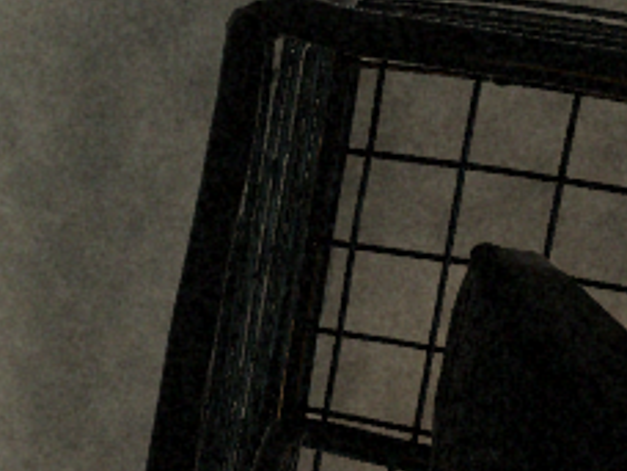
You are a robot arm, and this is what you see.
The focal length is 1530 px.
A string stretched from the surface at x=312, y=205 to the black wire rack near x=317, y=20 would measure 85 mm.
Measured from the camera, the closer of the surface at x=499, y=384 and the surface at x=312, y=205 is the surface at x=499, y=384.
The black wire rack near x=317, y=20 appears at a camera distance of 126 mm.
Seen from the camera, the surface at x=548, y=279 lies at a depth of 112 mm.
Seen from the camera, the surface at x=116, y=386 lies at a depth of 266 mm.
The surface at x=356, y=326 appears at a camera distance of 259 mm.
